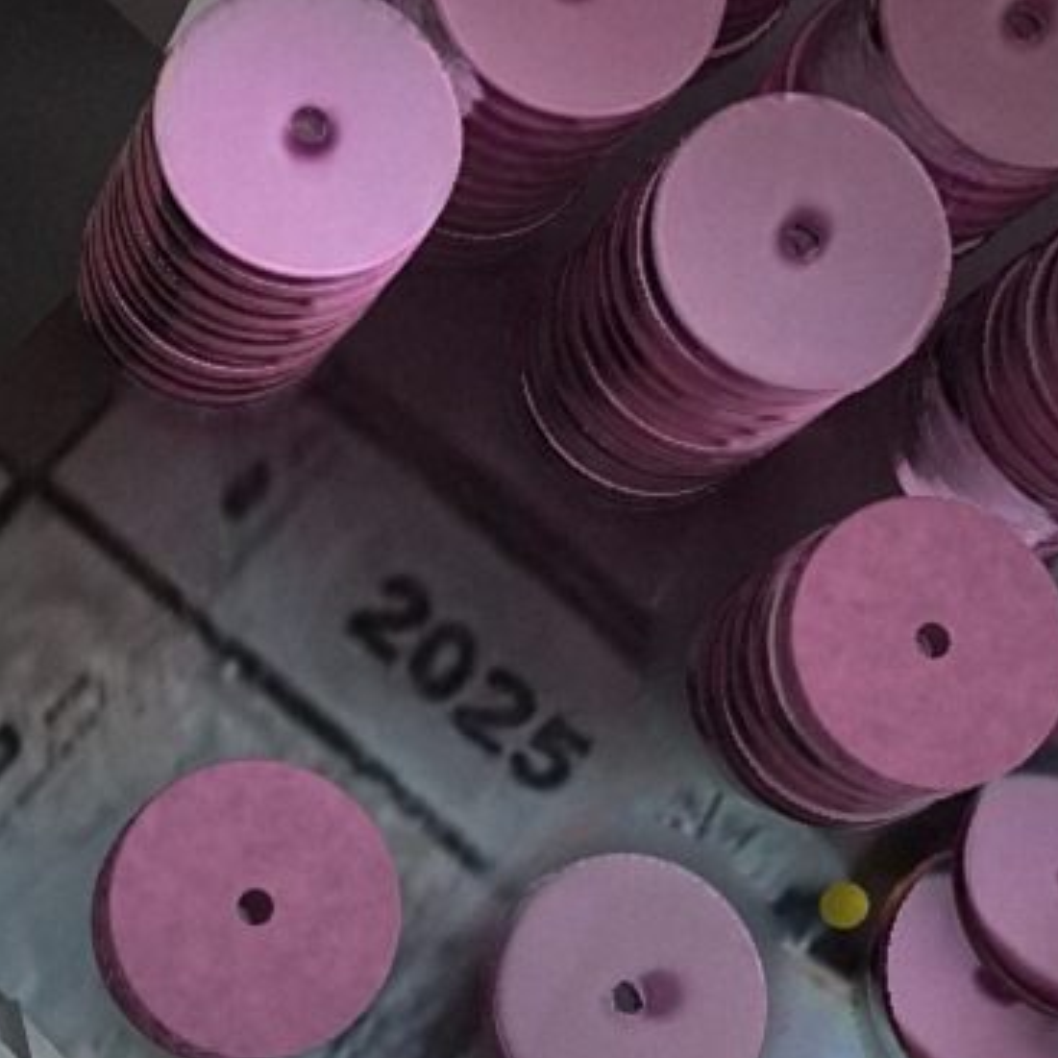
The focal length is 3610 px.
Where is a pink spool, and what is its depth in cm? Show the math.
Position in the image: (736, 240)
Endpoints: (686, 140), (905, 358)
Size in the image = √((905 - 686)² + (358 - 140)²) = 309 px
Real size ≈ 8.7 cm
Depth = focal length · real size / size in the image = 3610 · 8.7 / 309 = 101.6 cm
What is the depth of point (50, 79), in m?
1.802
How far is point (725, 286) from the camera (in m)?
1.015
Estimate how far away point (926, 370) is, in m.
1.160
